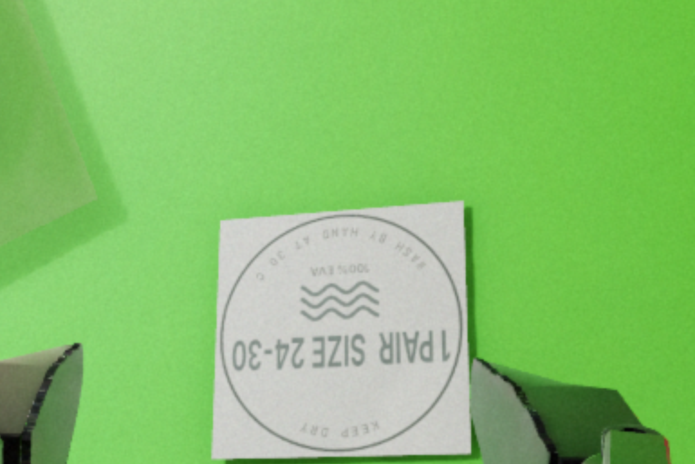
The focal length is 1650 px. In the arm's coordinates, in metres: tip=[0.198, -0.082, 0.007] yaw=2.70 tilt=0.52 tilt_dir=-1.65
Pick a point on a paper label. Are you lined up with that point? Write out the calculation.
Paper label: pixel (376, 333)
Spot straight below the gripper: (348, 455)
Offset right in the picture ≈ 0.005 m
Offset up in the picture ≈ 0.024 m
Picture right, in the arm's axes = (cos(yaw), sin(yaw)) = (cos(2.70), sin(2.70)) = (-0.904, 0.427)
Picture up, in the arm's axes = (-sin(yaw), cos(yaw)) = (-0.427, -0.904)
Move = offset right × picture right + offset up × picture up = 0.005 × (-0.904, 0.427) + 0.024 × (-0.427, -0.904) = (-0.015, -0.020) m
Goal = tip + move = (0.198, -0.082) + (-0.015, -0.020) = (0.183, -0.102) m
Length of the move = √((-0.015)² + (-0.020)²) = 0.025 m
Lined up (within 0.02 m)? 0.025 ≥ 0.02, so no
